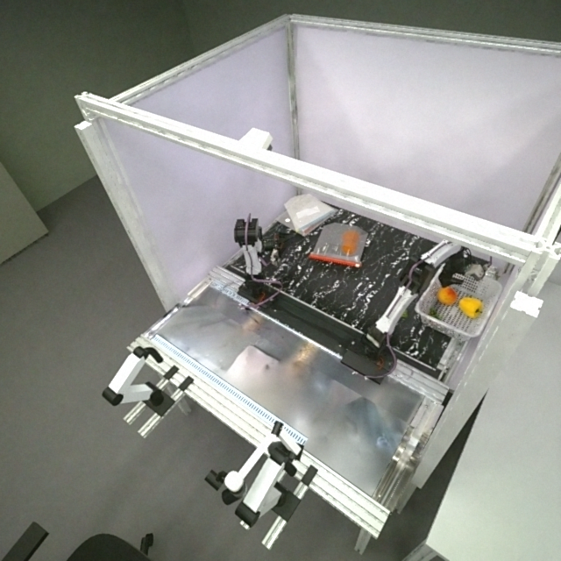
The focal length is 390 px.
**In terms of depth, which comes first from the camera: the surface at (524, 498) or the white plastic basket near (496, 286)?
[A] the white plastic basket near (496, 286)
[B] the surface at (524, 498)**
[B]

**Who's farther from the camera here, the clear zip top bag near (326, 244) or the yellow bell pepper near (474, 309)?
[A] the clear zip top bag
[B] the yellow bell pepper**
[A]

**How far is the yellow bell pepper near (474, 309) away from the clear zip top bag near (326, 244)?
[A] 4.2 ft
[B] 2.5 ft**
[B]

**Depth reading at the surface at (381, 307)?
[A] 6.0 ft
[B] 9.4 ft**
[A]

